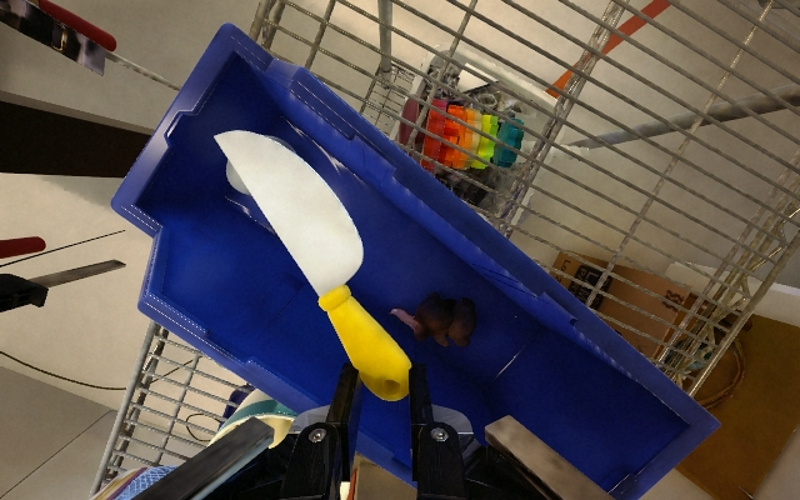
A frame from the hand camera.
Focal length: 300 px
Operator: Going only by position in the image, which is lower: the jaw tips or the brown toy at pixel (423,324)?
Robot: the jaw tips
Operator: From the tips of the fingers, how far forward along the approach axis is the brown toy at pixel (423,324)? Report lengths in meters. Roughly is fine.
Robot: 0.13 m
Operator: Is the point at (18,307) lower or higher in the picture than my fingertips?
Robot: higher
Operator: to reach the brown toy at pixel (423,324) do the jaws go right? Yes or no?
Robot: yes
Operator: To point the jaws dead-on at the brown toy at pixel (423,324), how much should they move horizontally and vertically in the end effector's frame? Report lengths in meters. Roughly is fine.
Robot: 0.03 m right and 0.03 m down
